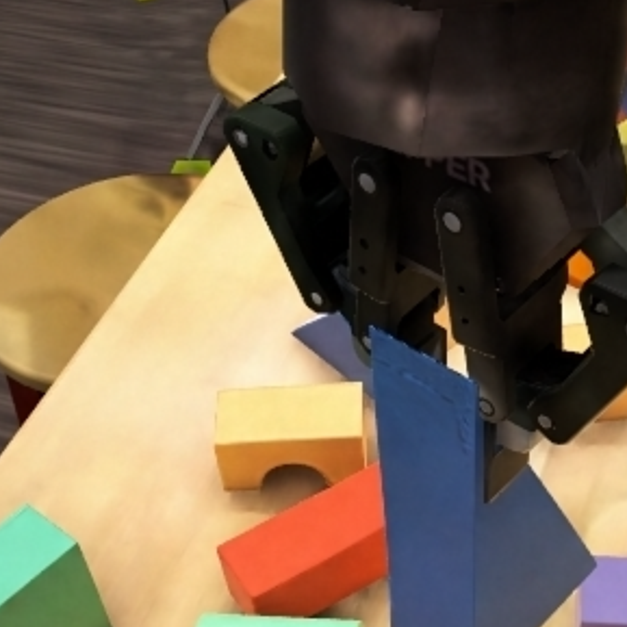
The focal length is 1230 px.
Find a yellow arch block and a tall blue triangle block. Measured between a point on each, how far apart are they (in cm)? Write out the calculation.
Yellow arch block: pixel (339, 419), depth ≈ 62.4 cm
Tall blue triangle block: pixel (521, 567), depth ≈ 39.6 cm
Offset across the image ≈ 8.7 cm
Depth offset = 62.4 - 39.6 = 22.8 cm
Straight-line distance = √(offset across the image² + depth offset²) = √(8.7² + 22.8²) = 24.4 cm
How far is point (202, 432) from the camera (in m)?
0.679
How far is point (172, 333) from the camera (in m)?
0.734
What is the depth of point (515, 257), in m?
0.276
